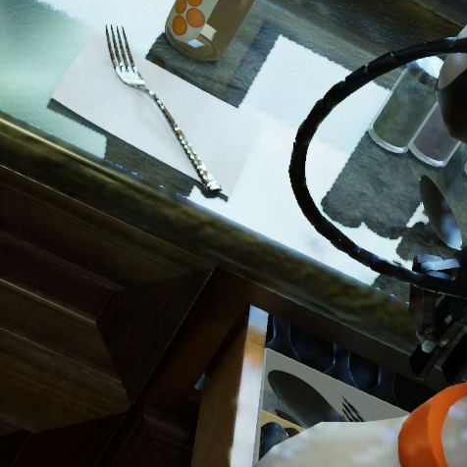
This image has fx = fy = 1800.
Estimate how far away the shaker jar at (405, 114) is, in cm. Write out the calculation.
Physical size ~ 4.3 cm
Edge pixels: (384, 101), (423, 126)
Size in pixels = sqrt((423 - 384)**2 + (126 - 101)**2) = 46 px
Distance = focal length * physical size / size in pixels = 1800 * 4.3 / 46 = 168.3 cm
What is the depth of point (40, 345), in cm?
148.0
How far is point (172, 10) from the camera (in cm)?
160.1
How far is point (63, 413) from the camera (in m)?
1.513
